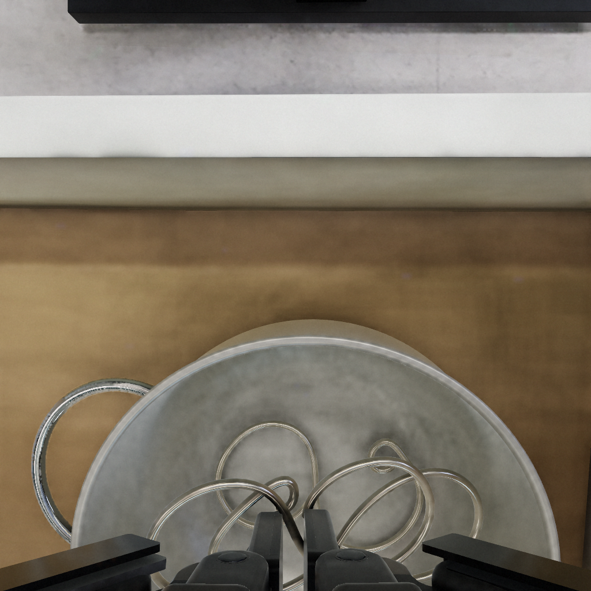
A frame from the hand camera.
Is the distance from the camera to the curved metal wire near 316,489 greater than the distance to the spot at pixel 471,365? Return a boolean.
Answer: False
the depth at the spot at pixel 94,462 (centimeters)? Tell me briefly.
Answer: It's 13.2 cm away.
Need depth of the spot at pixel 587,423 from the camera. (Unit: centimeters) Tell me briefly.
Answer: 18.8 cm or so.
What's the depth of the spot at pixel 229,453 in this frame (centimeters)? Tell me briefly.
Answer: The depth is 19.0 cm.
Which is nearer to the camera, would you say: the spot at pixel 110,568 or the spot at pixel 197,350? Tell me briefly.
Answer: I'd say the spot at pixel 110,568.
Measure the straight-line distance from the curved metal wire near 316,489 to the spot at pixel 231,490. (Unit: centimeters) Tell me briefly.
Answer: ~7.4 cm
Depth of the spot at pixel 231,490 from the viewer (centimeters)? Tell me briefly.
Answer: Maybe 19.6 cm.
